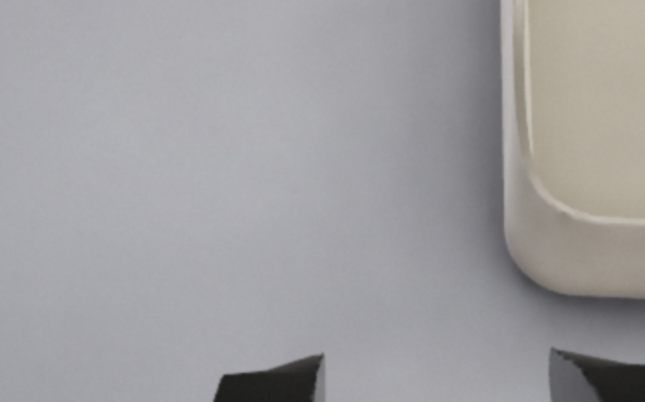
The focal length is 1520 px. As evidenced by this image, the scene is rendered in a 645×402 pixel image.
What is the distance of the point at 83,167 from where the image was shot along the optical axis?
406 millimetres

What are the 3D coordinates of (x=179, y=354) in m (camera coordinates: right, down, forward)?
(-0.035, 0.038, 0.378)

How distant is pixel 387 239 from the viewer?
396 mm

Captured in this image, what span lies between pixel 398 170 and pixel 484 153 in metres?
0.024

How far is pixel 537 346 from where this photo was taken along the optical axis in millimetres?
380

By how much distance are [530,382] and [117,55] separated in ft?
0.481

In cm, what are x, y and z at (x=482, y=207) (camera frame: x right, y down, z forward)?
(4.2, 0.2, 40.1)

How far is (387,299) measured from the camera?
0.387 metres

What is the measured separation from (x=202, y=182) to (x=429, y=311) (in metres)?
0.070

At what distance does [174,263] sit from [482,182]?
0.084 meters

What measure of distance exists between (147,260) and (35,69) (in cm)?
6.9

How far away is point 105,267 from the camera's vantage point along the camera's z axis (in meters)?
0.390

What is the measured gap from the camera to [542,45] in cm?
42.6

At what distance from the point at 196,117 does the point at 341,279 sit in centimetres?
6.3

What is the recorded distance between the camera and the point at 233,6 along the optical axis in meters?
0.434

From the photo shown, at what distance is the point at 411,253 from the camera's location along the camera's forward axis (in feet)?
1.292

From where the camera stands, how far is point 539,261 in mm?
374

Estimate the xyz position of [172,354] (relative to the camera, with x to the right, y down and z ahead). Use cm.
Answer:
(-3.7, 3.8, 37.8)
